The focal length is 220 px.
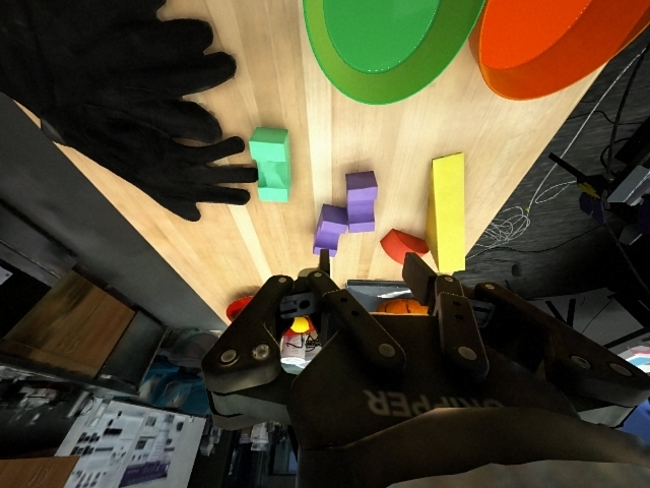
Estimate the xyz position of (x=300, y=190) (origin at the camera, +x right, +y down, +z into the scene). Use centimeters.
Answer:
(-3.5, -7.6, 30.8)

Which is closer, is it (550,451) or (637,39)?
(550,451)

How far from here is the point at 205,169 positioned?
273 mm

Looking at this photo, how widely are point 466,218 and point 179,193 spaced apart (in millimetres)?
430

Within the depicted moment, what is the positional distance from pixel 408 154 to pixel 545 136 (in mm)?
155

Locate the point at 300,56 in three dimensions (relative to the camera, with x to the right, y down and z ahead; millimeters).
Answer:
(-23, -173, 199)

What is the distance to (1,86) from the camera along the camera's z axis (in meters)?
0.207

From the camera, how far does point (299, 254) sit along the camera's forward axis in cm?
41.6

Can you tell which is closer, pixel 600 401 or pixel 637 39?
pixel 600 401

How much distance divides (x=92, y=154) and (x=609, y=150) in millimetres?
949

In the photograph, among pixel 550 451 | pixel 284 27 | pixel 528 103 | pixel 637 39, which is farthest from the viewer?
pixel 637 39

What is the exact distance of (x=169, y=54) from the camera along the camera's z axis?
0.616ft

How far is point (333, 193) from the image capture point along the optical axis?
1.021 feet

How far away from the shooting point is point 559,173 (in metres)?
1.345

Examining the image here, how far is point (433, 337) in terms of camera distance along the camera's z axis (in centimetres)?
8.1

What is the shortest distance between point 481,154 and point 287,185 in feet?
0.798

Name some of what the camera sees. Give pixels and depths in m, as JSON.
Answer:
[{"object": "purple notched block", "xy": [333, 215], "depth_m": 0.312}, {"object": "green block", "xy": [261, 147], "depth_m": 0.224}, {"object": "black glove", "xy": [96, 137], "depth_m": 0.235}, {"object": "yellow wedge block", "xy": [442, 229], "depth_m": 0.302}]

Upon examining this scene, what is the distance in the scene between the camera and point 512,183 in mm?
298
